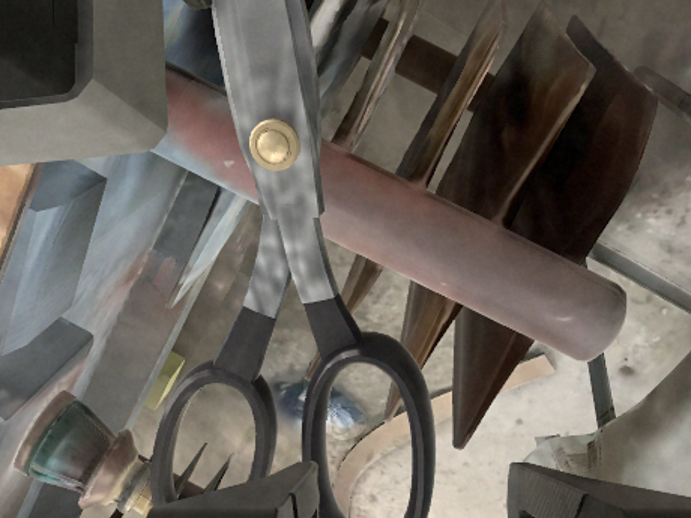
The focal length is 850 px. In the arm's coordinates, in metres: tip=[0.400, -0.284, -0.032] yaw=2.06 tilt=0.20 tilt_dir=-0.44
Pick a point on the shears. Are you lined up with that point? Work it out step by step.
Shears: at (268, 72)
Spot straight below the gripper: (424, 413)
Gap right in the image ≈ -0.042 m
Gap up in the image ≈ 0.093 m
Image right, in the arm's axes = (cos(yaw), sin(yaw)) = (cos(2.06), sin(2.06)) = (-0.470, 0.883)
Image up, in the arm's axes = (-sin(yaw), cos(yaw)) = (-0.883, -0.470)
Move = gap right * image right + gap up * image up = -0.042 * (-0.470, 0.883) + 0.093 * (-0.883, -0.470) = (-0.062, -0.081) m
Goal = tip + move = (0.400, -0.284) + (-0.062, -0.081) = (0.338, -0.365) m
Distance to move = sqrt((-0.062)^2 + (-0.081)^2) = 0.102 m
Lined up (within 0.02 m)? 0.102 >= 0.02, so no
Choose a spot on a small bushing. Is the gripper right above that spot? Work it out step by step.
Small bushing: at (96, 469)
Spot straight below the gripper: (424, 413)
Gap right in the image ≈ -0.188 m
Gap up in the image ≈ -0.142 m
Image right, in the arm's axes = (cos(yaw), sin(yaw)) = (cos(2.06), sin(2.06)) = (-0.470, 0.883)
Image up, in the arm's axes = (-sin(yaw), cos(yaw)) = (-0.883, -0.470)
Move = gap right * image right + gap up * image up = -0.188 * (-0.470, 0.883) + (-0.142) * (-0.883, -0.470) = (0.214, -0.099) m
Goal = tip + move = (0.400, -0.284) + (0.214, -0.099) = (0.614, -0.383) m
Distance to move = sqrt(0.214^2 + (-0.099)^2) = 0.236 m
Lined up (within 0.02 m)? 0.236 >= 0.02, so no
